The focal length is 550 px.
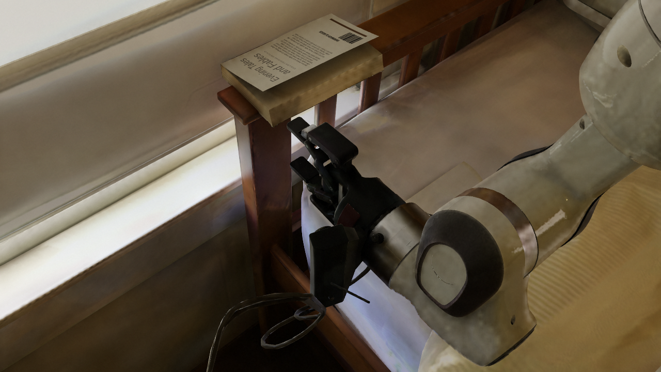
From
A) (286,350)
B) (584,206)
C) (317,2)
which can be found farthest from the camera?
(286,350)

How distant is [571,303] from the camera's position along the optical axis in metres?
0.65

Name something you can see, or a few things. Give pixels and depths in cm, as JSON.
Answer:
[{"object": "white book", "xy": [303, 80], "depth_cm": 74.5}]

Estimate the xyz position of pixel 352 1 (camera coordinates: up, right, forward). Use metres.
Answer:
(0.302, 0.037, 0.909)

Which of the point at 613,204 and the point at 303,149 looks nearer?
the point at 613,204

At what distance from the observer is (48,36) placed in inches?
23.22

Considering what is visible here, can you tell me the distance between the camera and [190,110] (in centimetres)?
80.2

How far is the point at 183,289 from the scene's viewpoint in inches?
44.64

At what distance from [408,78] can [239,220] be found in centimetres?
43.3

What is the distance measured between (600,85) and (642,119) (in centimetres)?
3.1

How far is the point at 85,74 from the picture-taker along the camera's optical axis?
64.8 centimetres

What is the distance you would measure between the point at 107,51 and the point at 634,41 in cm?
55.7

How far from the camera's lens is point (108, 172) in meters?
0.77

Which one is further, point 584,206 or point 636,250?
point 636,250

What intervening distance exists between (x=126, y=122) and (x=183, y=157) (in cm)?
21.6

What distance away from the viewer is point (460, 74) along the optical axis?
97.7 cm

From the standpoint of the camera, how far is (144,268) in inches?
38.16

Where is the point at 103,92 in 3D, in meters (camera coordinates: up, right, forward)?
(0.114, -0.279, 0.680)
